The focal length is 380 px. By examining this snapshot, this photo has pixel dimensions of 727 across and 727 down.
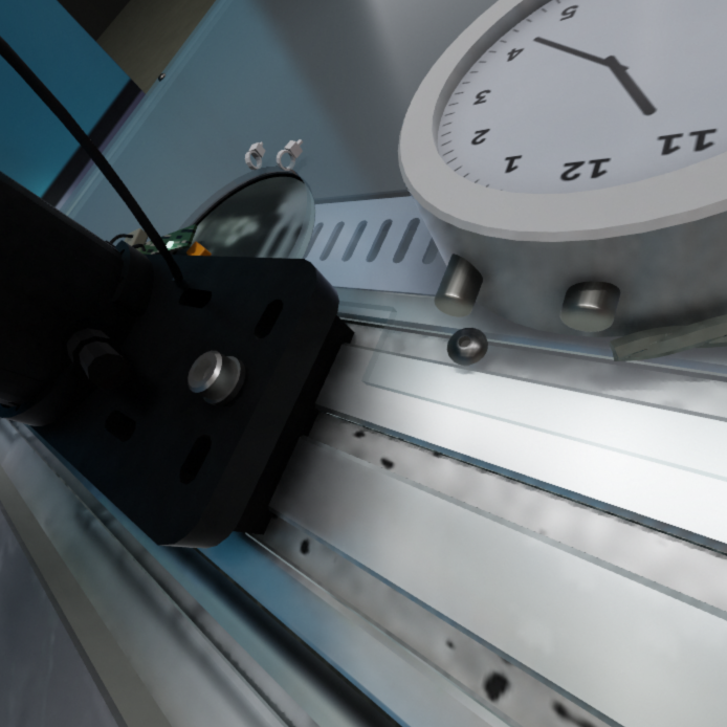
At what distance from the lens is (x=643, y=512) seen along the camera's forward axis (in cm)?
6.5

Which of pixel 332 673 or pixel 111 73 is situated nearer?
pixel 332 673

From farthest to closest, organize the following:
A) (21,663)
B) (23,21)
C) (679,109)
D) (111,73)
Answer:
(111,73)
(23,21)
(21,663)
(679,109)

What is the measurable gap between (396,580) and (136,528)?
94mm

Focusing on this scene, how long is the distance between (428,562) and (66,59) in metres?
0.521

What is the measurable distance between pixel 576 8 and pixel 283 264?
0.085 meters

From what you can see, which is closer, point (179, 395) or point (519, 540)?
point (519, 540)

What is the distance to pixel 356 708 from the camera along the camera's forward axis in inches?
2.90

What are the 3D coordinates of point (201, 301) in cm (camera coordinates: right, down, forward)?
(-5.1, -2.0, 12.2)

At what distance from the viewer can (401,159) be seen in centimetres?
8.3

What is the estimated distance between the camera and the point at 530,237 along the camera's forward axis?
59 mm

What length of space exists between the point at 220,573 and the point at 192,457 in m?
0.039

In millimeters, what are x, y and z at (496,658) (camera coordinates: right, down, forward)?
(24, 54, 70)

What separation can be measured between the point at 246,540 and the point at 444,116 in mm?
116

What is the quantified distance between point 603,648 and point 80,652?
133 millimetres

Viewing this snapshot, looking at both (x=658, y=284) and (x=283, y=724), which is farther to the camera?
(x=283, y=724)

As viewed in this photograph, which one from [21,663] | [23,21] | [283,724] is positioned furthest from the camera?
[23,21]

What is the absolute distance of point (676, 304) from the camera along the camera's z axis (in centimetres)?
6.4

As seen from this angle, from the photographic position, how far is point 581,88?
7.1 centimetres

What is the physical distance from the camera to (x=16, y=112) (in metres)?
0.341

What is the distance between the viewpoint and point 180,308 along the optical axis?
0.114 metres

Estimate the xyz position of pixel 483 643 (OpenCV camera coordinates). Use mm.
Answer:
(21, 50, 68)

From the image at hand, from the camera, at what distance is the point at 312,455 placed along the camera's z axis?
0.104 m
